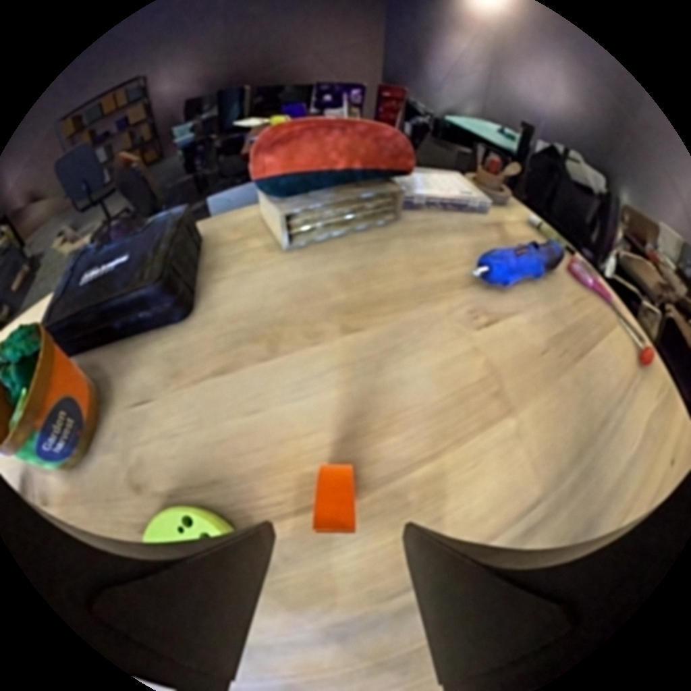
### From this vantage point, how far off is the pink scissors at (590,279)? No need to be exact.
32 cm, roughly.

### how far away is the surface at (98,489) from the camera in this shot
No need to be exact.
It's 16 cm away.

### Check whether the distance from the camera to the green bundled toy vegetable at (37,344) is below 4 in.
No

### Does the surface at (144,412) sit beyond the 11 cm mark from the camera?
Yes

